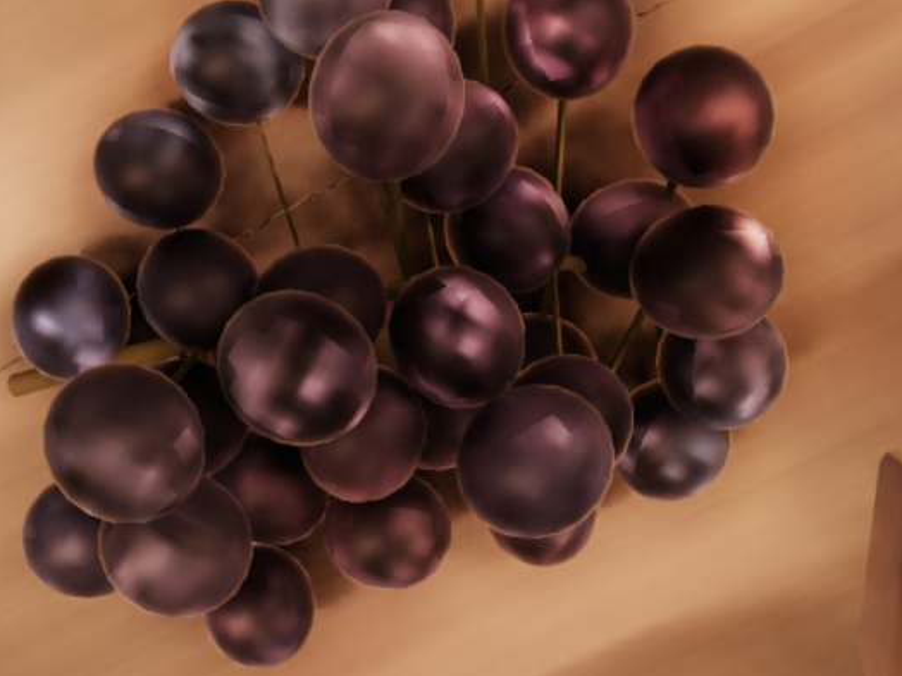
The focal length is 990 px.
Q1. Estimate the distance from the camera to the dark red grapes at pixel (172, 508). I need it in millimeters. Tell me briefly.
A1. Close to 118 mm.

Q2. What is the two-direction offset between the gripper axis and point (766, 606), in millimeters? Tell me briefly.
A2. 79 mm right and 48 mm down, roughly.

Q3. How distant is point (185, 430) from the gripper fingertips, in millimeters? Tell me briefly.
A3. approx 23 mm

Q4. To get my fingers lined up with the dark red grapes, which way and how far do I move sideways, in millimeters? Tell me briefly.
A4. It comes to 19 mm left.

Q5. What's the vertical misalignment between the gripper heading and point (47, 267), seen in the wrist cam, in millimeters? Tell me briefly.
A5. A correction of 16 mm up.

Q6. Where does point (47, 267) sit, left or right, with respect to the gripper? Tell me briefly.
A6. Going by the photo, left.

